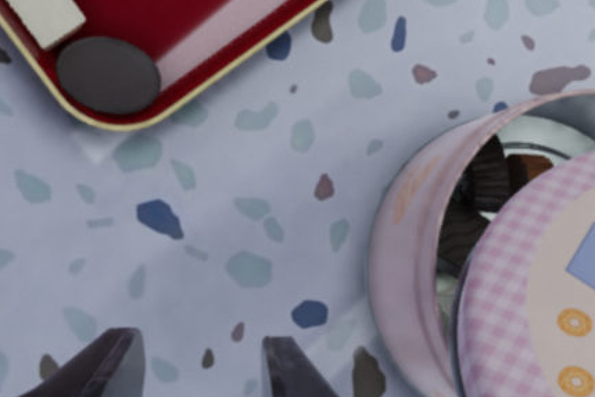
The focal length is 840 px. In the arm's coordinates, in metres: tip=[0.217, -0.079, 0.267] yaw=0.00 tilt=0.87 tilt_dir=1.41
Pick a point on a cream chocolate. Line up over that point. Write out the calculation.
Cream chocolate: pixel (43, 24)
Going straight down, the gripper lands at: (132, 289)
Error right in the image: about -0.035 m
Error up in the image: about 0.101 m
Image right, in the arm's axes = (cos(yaw), sin(yaw)) = (cos(0.00), sin(0.00)) = (1.000, 0.000)
Image up, in the arm's axes = (-sin(yaw), cos(yaw)) = (0.000, 1.000)
Move = error right * image right + error up * image up = -0.035 * (1.000, 0.000) + 0.101 * (0.000, 1.000) = (-0.035, 0.101) m
New position = tip + move = (0.217, -0.079) + (-0.035, 0.101) = (0.182, 0.022) m
Length of the move = sqrt((-0.035)^2 + 0.101^2) = 0.107 m
Already lined up (within 0.02 m)? 0.107 >= 0.02, so no
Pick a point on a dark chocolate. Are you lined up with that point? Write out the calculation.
Dark chocolate: pixel (107, 82)
Going straight down, the gripper lands at: (132, 289)
Error right in the image: about -0.011 m
Error up in the image: about 0.079 m
Image right, in the arm's axes = (cos(yaw), sin(yaw)) = (cos(0.00), sin(0.00)) = (1.000, 0.000)
Image up, in the arm's axes = (-sin(yaw), cos(yaw)) = (0.000, 1.000)
Move = error right * image right + error up * image up = -0.011 * (1.000, 0.000) + 0.079 * (0.000, 1.000) = (-0.011, 0.079) m
New position = tip + move = (0.217, -0.079) + (-0.011, 0.079) = (0.206, 0.000) m
Length of the move = sqrt((-0.011)^2 + 0.079^2) = 0.080 m
Lined up (within 0.02 m)? 0.080 >= 0.02, so no
